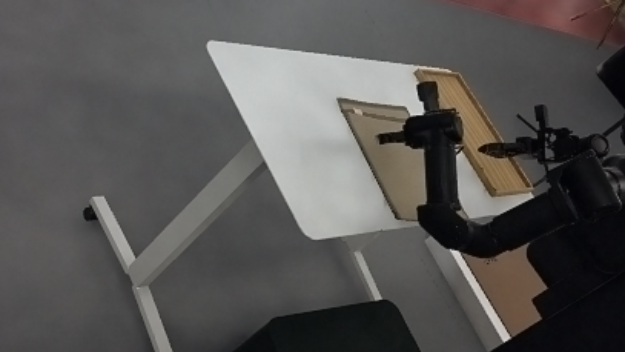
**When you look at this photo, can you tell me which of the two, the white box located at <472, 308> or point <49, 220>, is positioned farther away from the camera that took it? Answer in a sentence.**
For the white box located at <472, 308> versus point <49, 220>, the deeper object is the white box located at <472, 308>.

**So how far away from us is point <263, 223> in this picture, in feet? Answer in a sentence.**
The distance from the camera to point <263, 223> is 10.3 ft.

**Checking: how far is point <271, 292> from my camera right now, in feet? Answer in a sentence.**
Point <271, 292> sits 9.6 ft from the camera.

